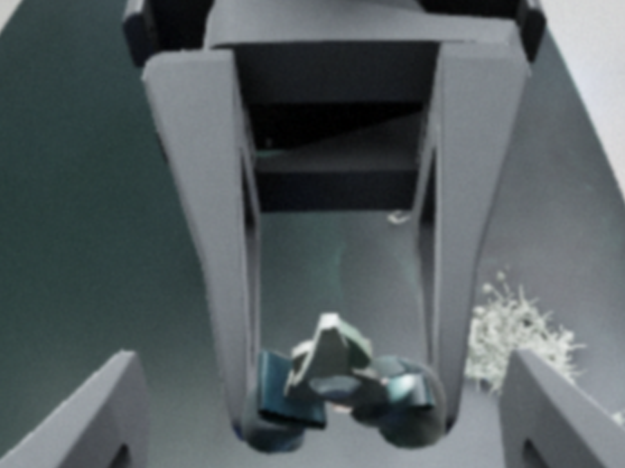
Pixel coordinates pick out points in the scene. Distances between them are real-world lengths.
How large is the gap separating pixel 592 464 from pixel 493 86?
88 mm

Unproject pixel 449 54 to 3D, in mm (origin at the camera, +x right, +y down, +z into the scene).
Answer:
(29, -38, 140)

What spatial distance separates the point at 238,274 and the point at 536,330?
1.035 ft

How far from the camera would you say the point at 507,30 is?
145 millimetres

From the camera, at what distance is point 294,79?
15.3 centimetres

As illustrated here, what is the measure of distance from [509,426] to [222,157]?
0.246 feet

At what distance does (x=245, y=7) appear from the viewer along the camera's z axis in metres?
0.15

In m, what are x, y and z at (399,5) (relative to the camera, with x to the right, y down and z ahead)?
(0.020, -0.053, 0.154)

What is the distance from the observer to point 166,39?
0.17 meters

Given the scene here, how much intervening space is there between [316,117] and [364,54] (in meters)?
0.05

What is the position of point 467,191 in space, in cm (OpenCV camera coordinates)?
(3.1, -0.8, 13.5)

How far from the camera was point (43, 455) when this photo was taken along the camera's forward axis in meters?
0.07

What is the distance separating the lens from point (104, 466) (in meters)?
0.09

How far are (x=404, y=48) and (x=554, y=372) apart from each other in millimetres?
80

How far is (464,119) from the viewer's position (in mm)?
137

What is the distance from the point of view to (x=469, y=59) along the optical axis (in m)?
0.14

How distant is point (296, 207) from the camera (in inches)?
7.85

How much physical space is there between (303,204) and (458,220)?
2.82 inches
